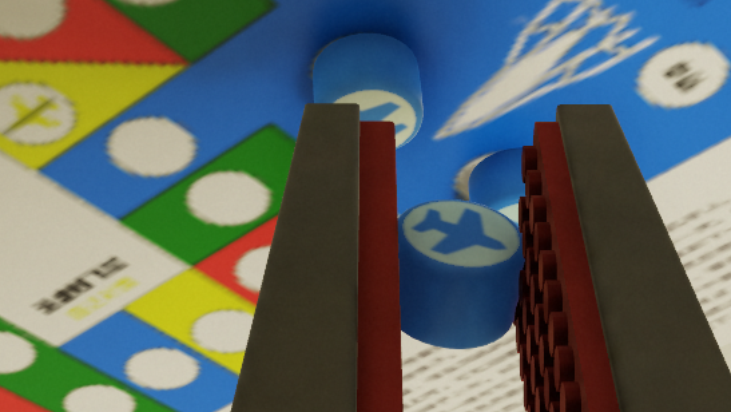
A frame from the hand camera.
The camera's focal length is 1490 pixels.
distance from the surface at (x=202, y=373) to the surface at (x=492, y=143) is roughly 6.1 cm
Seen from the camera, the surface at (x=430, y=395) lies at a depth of 22.4 cm.
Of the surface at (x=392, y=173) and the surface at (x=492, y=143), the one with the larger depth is the surface at (x=492, y=143).
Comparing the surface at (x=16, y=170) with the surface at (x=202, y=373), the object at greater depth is the surface at (x=202, y=373).
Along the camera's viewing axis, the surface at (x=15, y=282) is 19.7 cm out.
